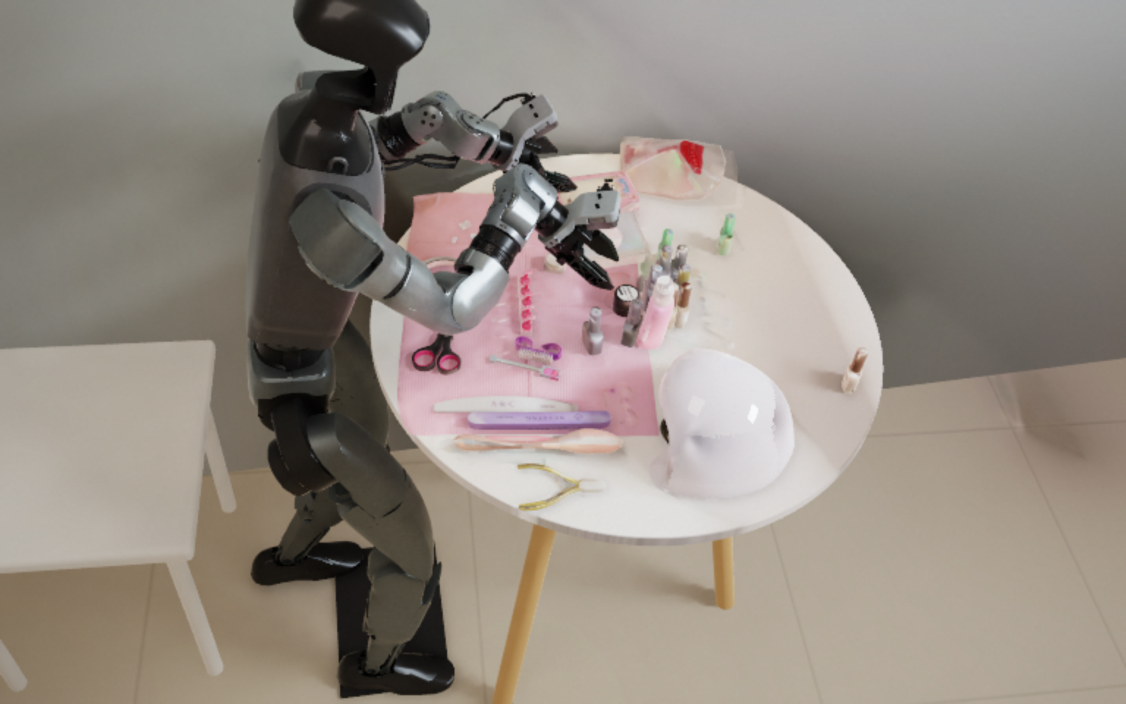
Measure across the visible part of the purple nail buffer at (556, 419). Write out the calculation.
Real size ~ 18.2 cm
Endpoints: (468, 421), (611, 419)
Size in the image = sqrt((611 - 468)**2 + (421 - 419)**2) = 143 px
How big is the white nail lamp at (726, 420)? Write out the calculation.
Real size ~ 17.9 cm
Endpoints: (722, 352), (731, 496)
Size in the image = sqrt((731 - 722)**2 + (496 - 352)**2) = 144 px
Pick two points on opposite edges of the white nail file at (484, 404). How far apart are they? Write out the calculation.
Real size ~ 18.3 cm
Endpoints: (432, 405), (574, 403)
Size in the image = sqrt((574 - 432)**2 + (405 - 403)**2) = 142 px
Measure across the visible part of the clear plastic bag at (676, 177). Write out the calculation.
Real size ~ 10.3 cm
Endpoints: (675, 203), (679, 139)
Size in the image = sqrt((679 - 675)**2 + (203 - 139)**2) = 64 px
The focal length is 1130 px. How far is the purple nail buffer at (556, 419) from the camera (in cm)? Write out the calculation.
Depth = focal length * real size / size in the image = 1130 * 18.2 / 143 = 143.8 cm
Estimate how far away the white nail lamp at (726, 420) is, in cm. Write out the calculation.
Depth = focal length * real size / size in the image = 1130 * 17.9 / 144 = 140.5 cm
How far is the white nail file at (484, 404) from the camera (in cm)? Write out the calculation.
Depth = focal length * real size / size in the image = 1130 * 18.3 / 142 = 145.6 cm
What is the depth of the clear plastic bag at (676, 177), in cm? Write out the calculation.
Depth = focal length * real size / size in the image = 1130 * 10.3 / 64 = 181.9 cm
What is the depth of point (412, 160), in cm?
156.1
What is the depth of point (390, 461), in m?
1.58
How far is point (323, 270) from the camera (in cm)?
120.0
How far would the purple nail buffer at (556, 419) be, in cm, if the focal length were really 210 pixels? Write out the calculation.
Depth = focal length * real size / size in the image = 210 * 18.2 / 143 = 26.7 cm
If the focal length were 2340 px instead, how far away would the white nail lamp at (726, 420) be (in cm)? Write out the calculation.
Depth = focal length * real size / size in the image = 2340 * 17.9 / 144 = 290.9 cm
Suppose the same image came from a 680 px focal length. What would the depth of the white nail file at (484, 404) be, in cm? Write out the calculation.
Depth = focal length * real size / size in the image = 680 * 18.3 / 142 = 87.6 cm
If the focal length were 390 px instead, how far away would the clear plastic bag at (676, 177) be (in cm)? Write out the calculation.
Depth = focal length * real size / size in the image = 390 * 10.3 / 64 = 62.8 cm
